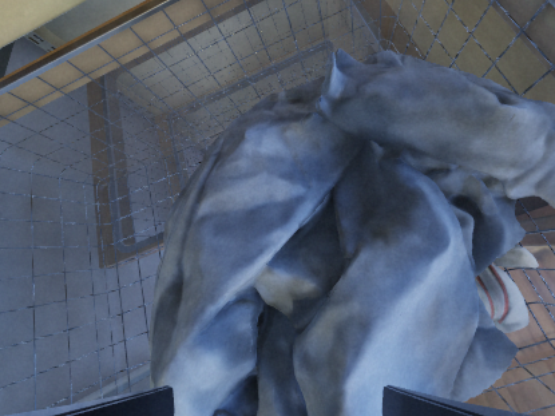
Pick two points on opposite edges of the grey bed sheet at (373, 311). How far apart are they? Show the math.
Real size: about 24.3 cm
Opposite edges: (171, 207), (499, 377)
Size in the image = sqrt((499 - 171)^2 + (377 - 207)^2) = 369 px
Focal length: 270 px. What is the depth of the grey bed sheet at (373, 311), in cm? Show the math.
Depth = focal length * real size / size in the image = 270 * 24.3 / 369 = 17.8 cm
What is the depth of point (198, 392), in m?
0.130
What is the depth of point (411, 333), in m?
0.149
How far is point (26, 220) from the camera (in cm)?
31.1
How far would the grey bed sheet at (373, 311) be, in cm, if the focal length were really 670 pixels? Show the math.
Depth = focal length * real size / size in the image = 670 * 24.3 / 369 = 44.1 cm
